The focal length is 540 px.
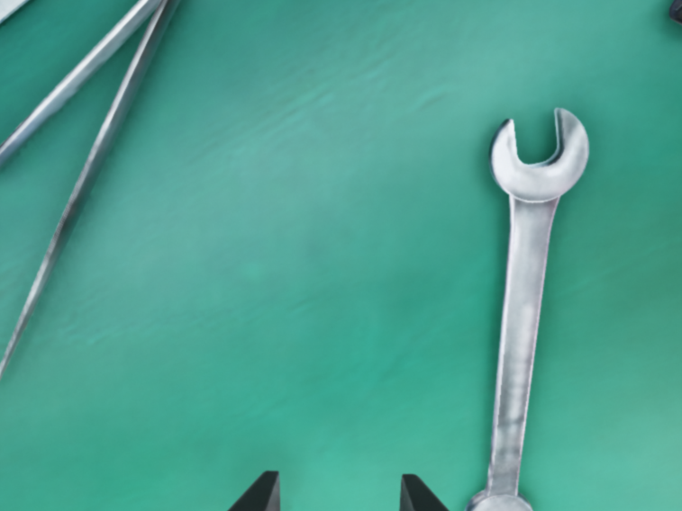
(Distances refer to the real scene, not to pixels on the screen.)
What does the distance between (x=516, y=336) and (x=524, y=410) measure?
0.022m

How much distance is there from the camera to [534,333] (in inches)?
5.42

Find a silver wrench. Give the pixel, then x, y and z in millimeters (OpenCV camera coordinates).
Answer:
[530, 212], at (45, -10, 128)

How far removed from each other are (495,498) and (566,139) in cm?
10.0

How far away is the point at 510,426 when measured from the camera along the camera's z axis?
0.146m

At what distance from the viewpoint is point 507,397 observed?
0.470ft

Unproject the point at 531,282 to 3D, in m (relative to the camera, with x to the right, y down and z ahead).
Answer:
(0.047, 0.007, 0.133)

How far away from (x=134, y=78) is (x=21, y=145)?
0.033 metres

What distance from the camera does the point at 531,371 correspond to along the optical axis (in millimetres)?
141

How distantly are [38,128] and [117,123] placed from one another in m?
0.019

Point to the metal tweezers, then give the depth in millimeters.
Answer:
(106,138), 120 millimeters

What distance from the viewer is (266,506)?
88 mm

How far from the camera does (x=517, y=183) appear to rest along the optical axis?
125 millimetres

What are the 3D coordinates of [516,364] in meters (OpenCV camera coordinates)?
(0.046, 0.028, 0.140)

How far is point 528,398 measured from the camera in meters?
0.144

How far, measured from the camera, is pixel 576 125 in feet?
0.398

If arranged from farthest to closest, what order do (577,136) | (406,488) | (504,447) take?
(504,447), (577,136), (406,488)

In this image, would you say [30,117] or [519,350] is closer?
[30,117]

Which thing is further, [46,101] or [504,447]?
[504,447]
